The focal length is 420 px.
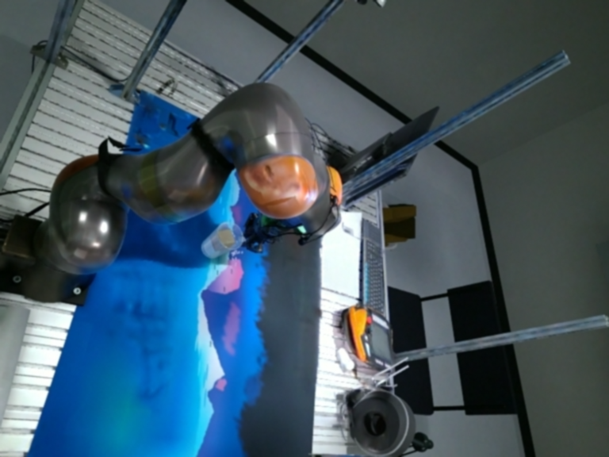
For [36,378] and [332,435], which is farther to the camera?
[332,435]

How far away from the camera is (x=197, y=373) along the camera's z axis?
120.1 centimetres

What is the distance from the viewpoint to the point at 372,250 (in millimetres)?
1878

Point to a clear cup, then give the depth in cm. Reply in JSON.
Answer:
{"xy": [217, 249], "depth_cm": 127.3}

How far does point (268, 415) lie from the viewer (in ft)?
4.247

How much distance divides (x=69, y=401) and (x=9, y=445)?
0.132m

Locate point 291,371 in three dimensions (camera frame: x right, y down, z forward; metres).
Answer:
(-0.044, 0.483, 1.404)

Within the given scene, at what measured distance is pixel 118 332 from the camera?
3.626 feet

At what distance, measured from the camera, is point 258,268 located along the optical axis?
4.816 feet

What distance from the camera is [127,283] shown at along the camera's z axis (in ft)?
3.820

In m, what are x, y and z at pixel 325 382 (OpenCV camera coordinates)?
(0.075, 0.550, 1.483)

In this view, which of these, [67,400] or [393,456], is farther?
[393,456]

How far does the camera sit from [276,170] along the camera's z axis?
630 mm

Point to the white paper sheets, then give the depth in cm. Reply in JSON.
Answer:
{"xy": [342, 263], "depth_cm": 175.1}

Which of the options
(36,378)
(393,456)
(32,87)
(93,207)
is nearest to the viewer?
(93,207)

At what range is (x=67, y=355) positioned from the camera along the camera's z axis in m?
1.016

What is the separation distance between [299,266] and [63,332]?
811 millimetres

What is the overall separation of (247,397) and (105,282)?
53.9 centimetres

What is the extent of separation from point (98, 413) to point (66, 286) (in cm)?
31.9
